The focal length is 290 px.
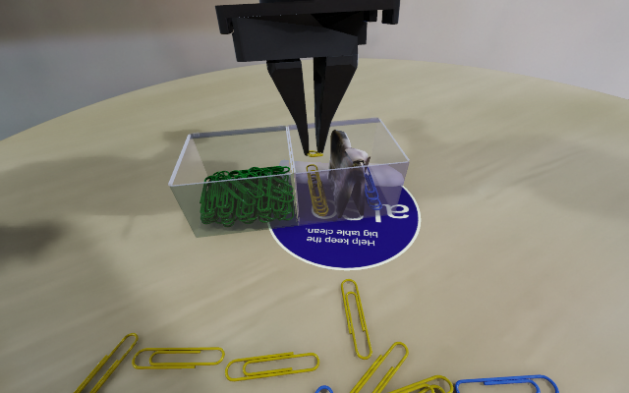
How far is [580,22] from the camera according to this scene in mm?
617

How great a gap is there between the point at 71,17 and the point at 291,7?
0.637 meters

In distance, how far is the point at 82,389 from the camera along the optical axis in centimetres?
14.9

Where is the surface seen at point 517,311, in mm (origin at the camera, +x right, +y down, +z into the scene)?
(122, 70, 176)

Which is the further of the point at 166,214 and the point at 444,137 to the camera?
the point at 444,137

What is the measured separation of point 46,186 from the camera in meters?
0.286

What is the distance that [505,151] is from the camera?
0.311 m

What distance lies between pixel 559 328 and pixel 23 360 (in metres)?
0.304

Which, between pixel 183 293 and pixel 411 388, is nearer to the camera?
pixel 411 388

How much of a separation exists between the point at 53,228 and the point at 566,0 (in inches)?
35.70

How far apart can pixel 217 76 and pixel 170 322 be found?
46.2 cm

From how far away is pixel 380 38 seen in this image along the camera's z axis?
2.001ft

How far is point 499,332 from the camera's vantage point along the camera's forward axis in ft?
0.549

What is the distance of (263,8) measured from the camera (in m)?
0.154

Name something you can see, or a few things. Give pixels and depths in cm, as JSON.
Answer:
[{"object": "blue clip", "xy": [458, 382], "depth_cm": 14.7}, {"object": "yellow paper clip", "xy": [261, 374], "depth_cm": 15.2}]

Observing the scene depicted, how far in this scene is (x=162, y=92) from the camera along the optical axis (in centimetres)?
46.9

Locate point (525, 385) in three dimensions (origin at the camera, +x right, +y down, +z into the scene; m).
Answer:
(0.106, 0.095, 0.147)
